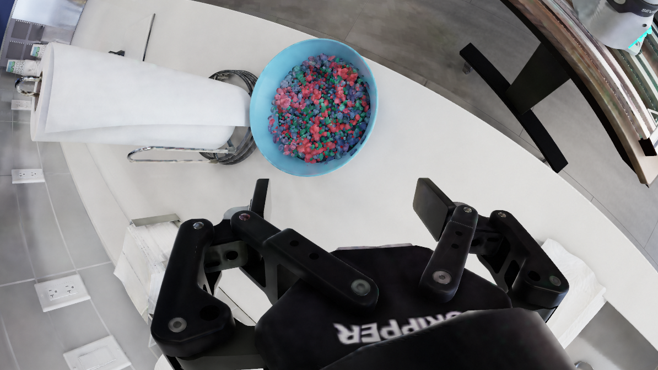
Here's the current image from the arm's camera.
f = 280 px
Am I to the right of the paper towel roll at x=195, y=117, meaning I should slide left? (Y/N)
Y
how far till the fingertips are even with the spot at x=328, y=47
No need to be exact.
22 centimeters
Determine whether the colored pebbles at x=334, y=97 is within 10 centimeters of the end-effector fingertips. (Y/N)
N
Along the gripper's own up/down axis, how far is the paper towel roll at x=195, y=117 from the gripper's pointing line? No need to be exact.
1 centimeter up
what's the forward distance to the paper towel roll at x=195, y=117 from the fingertips along the approach axis
No need to be exact.
17 centimeters
